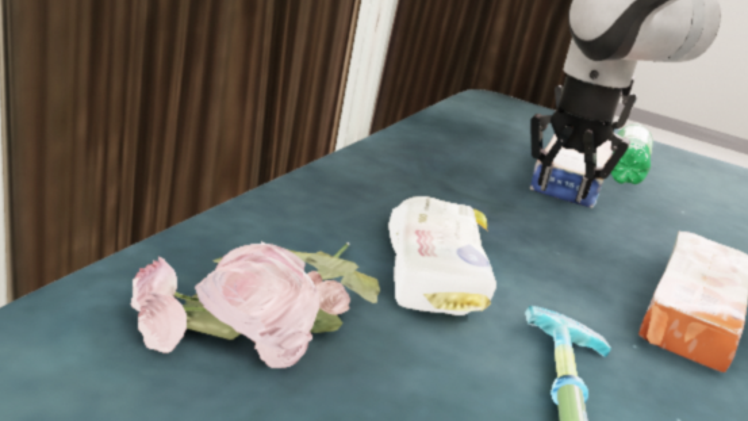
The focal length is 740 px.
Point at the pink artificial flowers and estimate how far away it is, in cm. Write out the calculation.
Position in the image: (288, 312)
Endpoints: (131, 305), (347, 305)
Apparent size = 347 - 131 = 216 px
Physical size ~ 18.4 cm
Depth = focal length * physical size / apparent size = 740 * 18.4 / 216 = 63.0 cm
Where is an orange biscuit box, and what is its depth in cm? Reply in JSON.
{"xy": [681, 324], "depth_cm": 73.8}
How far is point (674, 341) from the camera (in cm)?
74.6
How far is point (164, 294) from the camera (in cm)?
62.4
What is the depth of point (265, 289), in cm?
58.2
